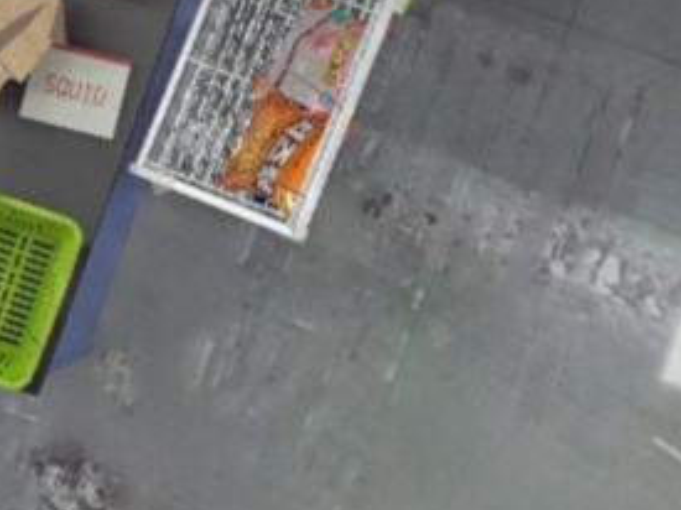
### Estimate, in the real 3D scene, the distance from the squid at (1, 25) to the white box at (63, 75).
about 0.17 m

### Out of the point at (241, 273) and the squid at (1, 25), which is closer in?
the squid at (1, 25)

### What's the depth to the point at (226, 283)?
about 5.28 m

### depth check: the snack rack at (357, 73) beyond the point at (637, 154)? True or false?
false

### What is the distance between the camera and the white box at (63, 75)?
about 4.37 m

